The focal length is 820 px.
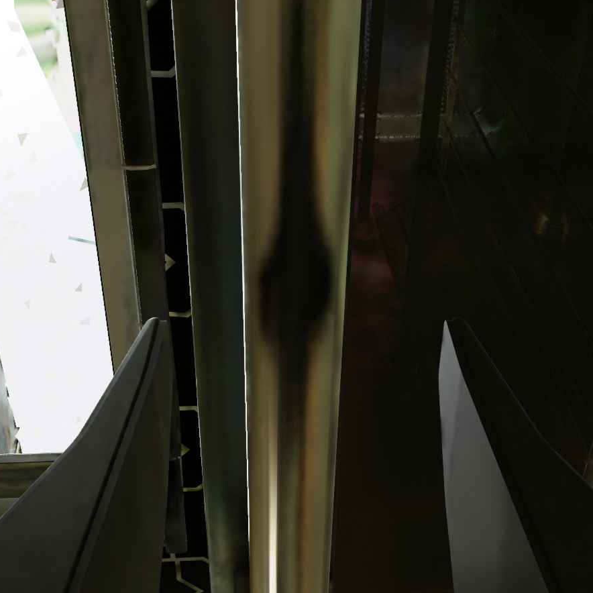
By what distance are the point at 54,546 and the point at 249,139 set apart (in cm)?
5.5

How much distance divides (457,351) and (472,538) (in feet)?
0.08

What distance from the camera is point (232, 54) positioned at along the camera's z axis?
14.1 centimetres

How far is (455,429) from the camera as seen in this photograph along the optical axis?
0.383ft

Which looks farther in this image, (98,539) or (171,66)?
(171,66)

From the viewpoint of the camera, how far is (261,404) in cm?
13.3

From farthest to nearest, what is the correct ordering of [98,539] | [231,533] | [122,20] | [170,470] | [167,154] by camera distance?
[170,470], [167,154], [122,20], [231,533], [98,539]

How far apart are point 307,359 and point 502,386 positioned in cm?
3.1

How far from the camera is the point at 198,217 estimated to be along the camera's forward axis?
158mm

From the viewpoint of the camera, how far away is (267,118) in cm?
10.5

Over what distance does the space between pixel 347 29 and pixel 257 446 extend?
0.233 ft

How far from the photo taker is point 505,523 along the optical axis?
9.5 centimetres

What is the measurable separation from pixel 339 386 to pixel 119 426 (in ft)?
0.15

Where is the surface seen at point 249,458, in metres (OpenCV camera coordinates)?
(-0.008, 0.028, 0.144)

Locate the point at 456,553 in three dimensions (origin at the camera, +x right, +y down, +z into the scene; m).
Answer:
(0.023, 0.037, 0.119)

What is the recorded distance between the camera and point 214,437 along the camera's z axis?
19.1cm

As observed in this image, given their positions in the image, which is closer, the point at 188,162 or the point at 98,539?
the point at 98,539

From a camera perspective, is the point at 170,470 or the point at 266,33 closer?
the point at 266,33

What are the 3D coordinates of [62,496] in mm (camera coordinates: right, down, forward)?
(-26, 22, 92)

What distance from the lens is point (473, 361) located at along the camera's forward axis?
11.4 centimetres

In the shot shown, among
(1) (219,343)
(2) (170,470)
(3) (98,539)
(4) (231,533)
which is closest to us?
(3) (98,539)

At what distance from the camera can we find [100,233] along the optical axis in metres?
0.74
